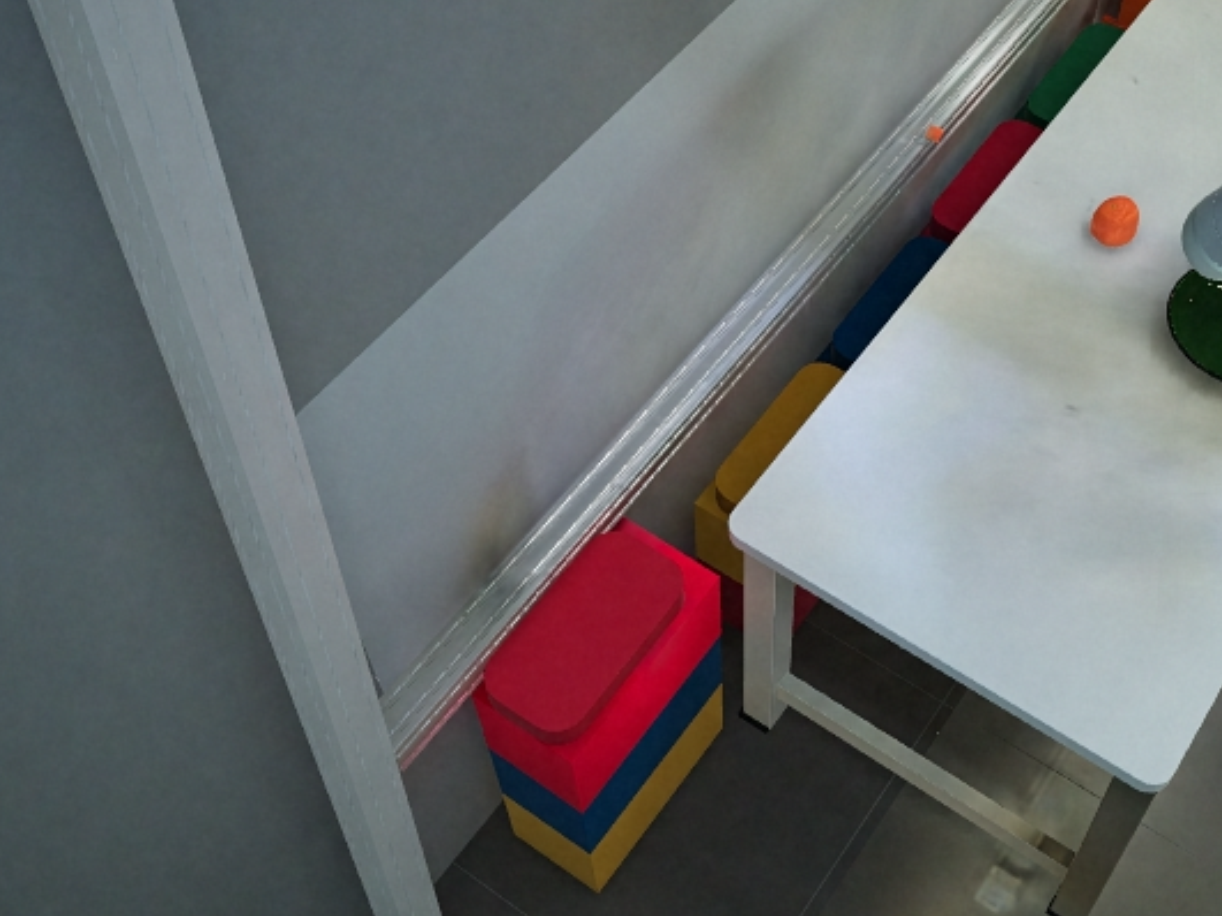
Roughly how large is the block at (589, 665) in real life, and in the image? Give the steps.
Physical span ≈ 33.5 cm
Edge pixels: (513, 766), (678, 551)
Apparent span = sqrt((678 - 513)^2 + (766 - 551)^2) = 271 px
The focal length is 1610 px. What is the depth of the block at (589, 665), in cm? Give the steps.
Depth = focal length * physical span / apparent span = 1610 * 33.5 / 271 = 199.0 cm
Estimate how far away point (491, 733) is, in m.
1.99
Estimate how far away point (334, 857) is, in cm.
194.7
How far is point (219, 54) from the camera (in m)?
1.15
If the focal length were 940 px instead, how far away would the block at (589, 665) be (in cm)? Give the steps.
Depth = focal length * physical span / apparent span = 940 * 33.5 / 271 = 116.2 cm
